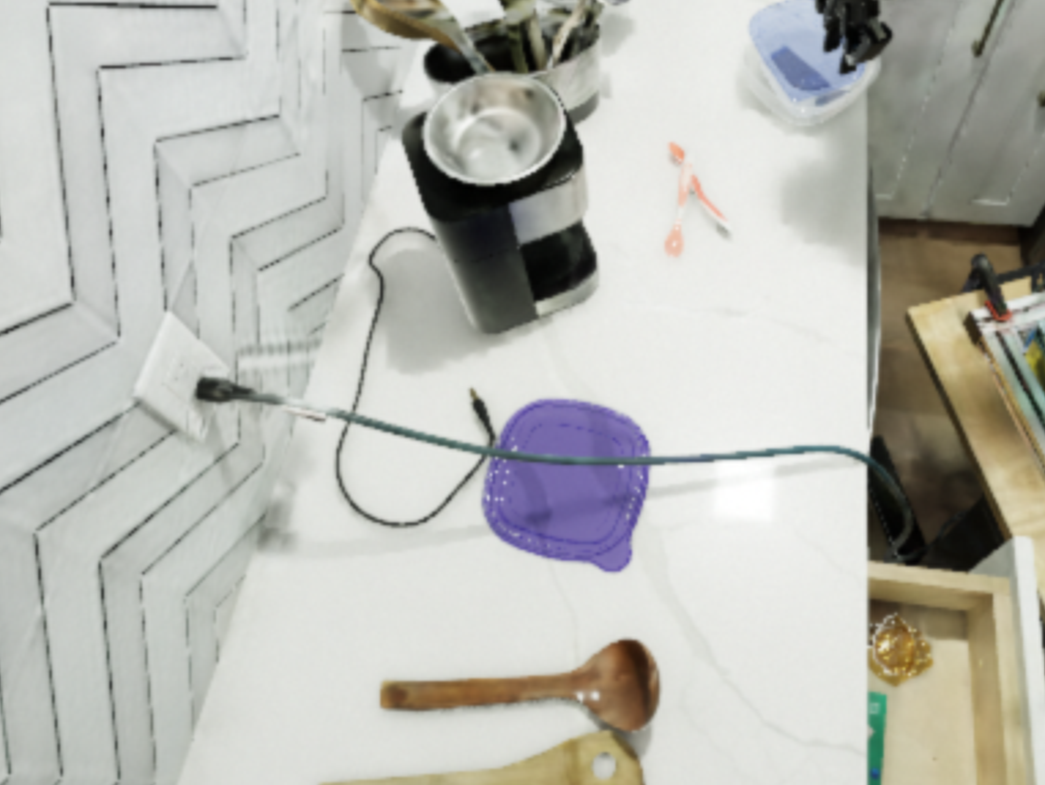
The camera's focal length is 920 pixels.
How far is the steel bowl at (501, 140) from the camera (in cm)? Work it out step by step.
Actual size ≈ 13.3 cm
Edge pixels: (424, 128), (562, 128)
Size in the image = 562 - 424 = 138 px
Distance from the camera = focal length * actual size / size in the image = 920 * 13.3 / 138 = 88.7 cm
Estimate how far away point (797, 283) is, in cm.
110.0
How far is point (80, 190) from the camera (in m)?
0.66
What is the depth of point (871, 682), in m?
1.05
